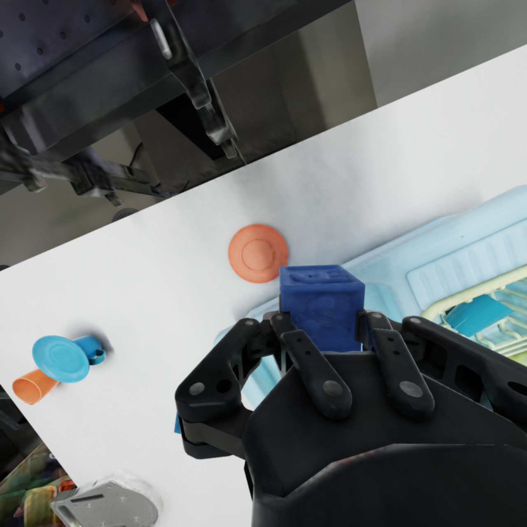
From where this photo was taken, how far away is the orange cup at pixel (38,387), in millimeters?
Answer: 364 mm
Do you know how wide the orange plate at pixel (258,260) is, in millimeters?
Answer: 96 mm
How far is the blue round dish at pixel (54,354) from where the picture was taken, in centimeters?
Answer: 34.0 cm
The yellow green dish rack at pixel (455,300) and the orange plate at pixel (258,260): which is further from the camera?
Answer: the orange plate
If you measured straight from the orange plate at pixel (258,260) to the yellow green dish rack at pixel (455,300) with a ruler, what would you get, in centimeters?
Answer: 23.7 cm
